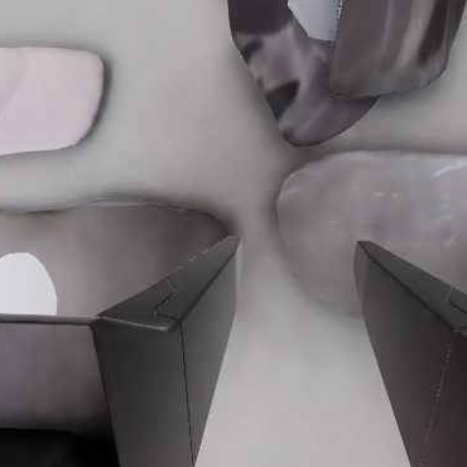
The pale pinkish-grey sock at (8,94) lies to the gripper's left.
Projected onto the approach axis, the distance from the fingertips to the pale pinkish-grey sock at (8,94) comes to 2.4 cm.
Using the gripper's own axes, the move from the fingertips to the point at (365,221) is 2.4 cm right, 0.5 cm up and 1.5 cm forward.
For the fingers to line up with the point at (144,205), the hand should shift 5.2 cm left.
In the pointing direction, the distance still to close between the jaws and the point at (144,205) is 1.4 cm.
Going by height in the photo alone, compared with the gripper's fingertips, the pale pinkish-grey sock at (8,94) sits higher.
